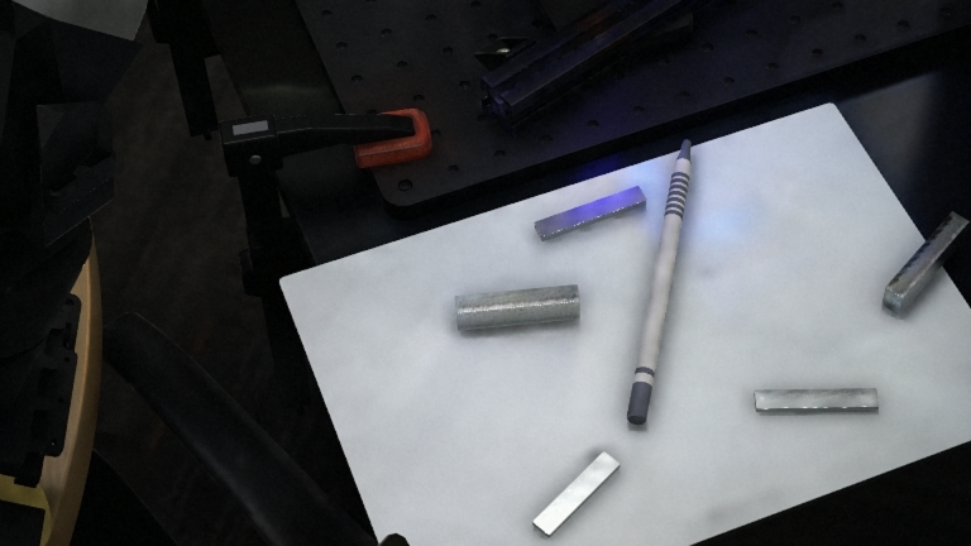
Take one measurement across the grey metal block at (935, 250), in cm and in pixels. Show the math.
True size ≈ 6.0 cm
Edges: (886, 308), (963, 218)
Size in pixels = √((963 - 886)² + (308 - 218)²) = 118 px
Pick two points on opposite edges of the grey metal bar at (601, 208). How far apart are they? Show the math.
True size ≈ 5.7 cm
Edges: (537, 232), (643, 194)
Size in pixels = √((643 - 537)² + (232 - 194)²) = 113 px
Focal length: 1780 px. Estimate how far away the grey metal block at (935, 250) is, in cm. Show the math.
Distance from the camera = focal length × true size / size in pixels = 1780 × 6.0 / 118 = 90.5 cm
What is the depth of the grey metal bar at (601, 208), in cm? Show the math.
Distance from the camera = focal length × true size / size in pixels = 1780 × 5.7 / 113 = 89.8 cm
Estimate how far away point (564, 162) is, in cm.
90.0
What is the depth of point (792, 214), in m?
0.88
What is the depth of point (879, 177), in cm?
88.9
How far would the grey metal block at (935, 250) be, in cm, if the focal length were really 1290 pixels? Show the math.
Distance from the camera = focal length × true size / size in pixels = 1290 × 6.0 / 118 = 65.6 cm
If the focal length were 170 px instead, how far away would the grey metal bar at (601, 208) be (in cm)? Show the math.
Distance from the camera = focal length × true size / size in pixels = 170 × 5.7 / 113 = 8.6 cm
